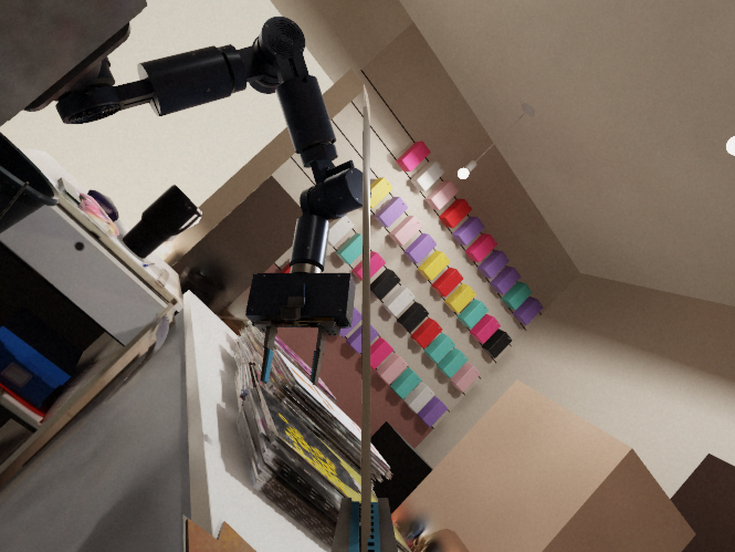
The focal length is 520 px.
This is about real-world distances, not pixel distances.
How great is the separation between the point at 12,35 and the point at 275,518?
56.2 cm

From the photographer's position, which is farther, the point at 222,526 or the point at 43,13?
the point at 222,526

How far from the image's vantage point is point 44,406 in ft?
4.40

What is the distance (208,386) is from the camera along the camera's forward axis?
876 millimetres

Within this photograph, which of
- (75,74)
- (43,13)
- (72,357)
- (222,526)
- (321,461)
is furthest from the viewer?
(72,357)

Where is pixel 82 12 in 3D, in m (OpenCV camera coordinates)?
(-0.260, -0.239, 0.475)

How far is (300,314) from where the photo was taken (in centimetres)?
77.1

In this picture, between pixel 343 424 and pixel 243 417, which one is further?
pixel 343 424

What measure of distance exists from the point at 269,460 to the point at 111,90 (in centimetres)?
58.1

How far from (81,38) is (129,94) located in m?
0.29

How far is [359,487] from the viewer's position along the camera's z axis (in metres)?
0.84

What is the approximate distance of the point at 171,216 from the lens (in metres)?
1.40

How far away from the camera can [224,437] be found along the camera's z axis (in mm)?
726

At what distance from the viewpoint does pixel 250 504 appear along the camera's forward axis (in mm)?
599

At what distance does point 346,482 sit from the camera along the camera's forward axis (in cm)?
78.1

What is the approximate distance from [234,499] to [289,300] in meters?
0.31

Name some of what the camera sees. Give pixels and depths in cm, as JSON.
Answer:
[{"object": "blue box", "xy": [3, 363], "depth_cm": 126.3}, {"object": "black tumbler", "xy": [140, 240], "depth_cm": 139.7}]

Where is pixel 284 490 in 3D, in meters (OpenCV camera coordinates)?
(-0.109, 0.279, 0.668)
